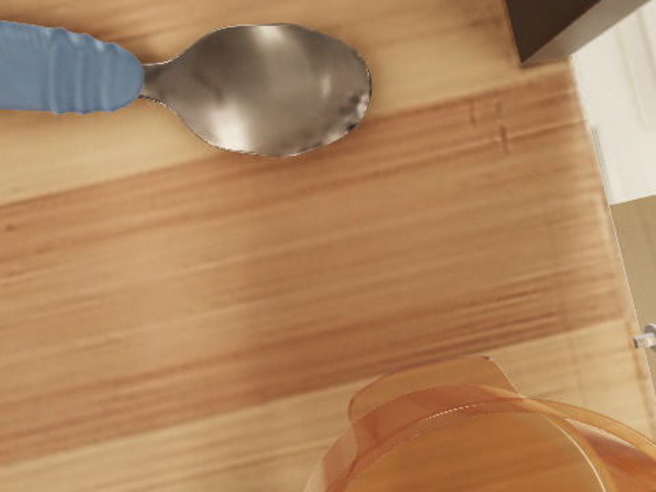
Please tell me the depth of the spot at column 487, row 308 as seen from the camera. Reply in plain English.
Its depth is about 6.2in.
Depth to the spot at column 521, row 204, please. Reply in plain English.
That's 6.2in.
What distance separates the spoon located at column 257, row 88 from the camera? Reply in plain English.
It's about 6.0in away.
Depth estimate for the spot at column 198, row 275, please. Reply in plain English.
The depth is 6.0in.
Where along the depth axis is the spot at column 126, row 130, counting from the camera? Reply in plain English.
5.9in or so.
